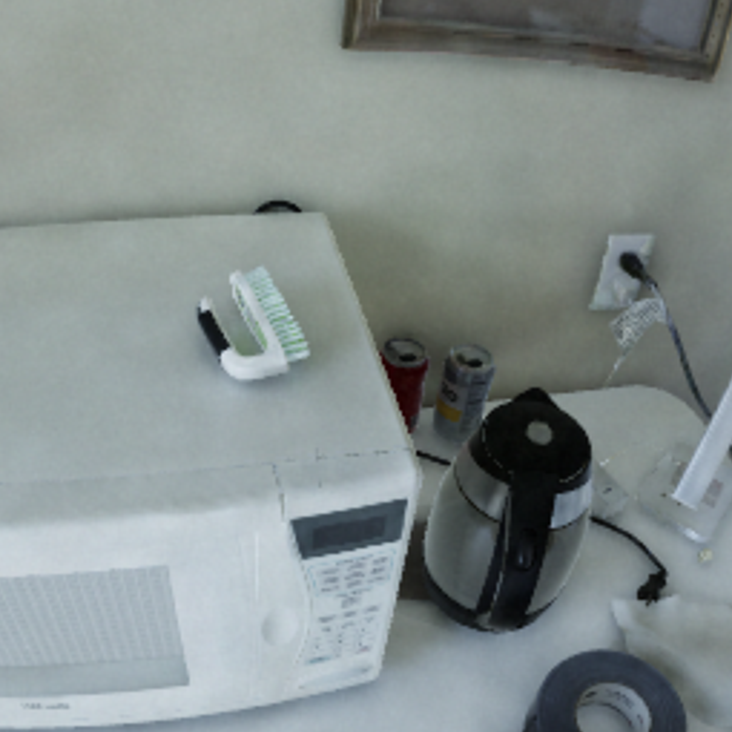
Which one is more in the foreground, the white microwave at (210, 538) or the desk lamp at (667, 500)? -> the white microwave
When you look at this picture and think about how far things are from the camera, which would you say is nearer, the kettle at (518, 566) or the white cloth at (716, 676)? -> the kettle
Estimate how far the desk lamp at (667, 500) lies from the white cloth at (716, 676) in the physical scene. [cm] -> 26.4 centimeters
